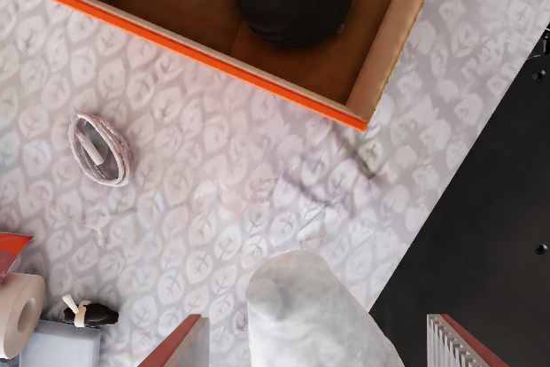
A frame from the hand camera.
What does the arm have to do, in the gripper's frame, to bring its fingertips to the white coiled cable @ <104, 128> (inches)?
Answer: 5.9 inches to the left, 3.4 inches up and 6.2 inches forward from the fingertips.
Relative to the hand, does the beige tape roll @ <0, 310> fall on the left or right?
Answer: It's left for the beige tape roll @ <0, 310>.
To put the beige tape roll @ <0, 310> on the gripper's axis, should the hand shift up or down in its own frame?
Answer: In the gripper's own frame, pointing straight at the beige tape roll @ <0, 310> requires the gripper to move down.
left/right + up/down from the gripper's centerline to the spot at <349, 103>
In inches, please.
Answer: 1.0 inches to the right and 4.1 inches up should do it.
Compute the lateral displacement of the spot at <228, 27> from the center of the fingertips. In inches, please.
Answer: Roughly 2.3 inches to the left for the spot at <228, 27>.
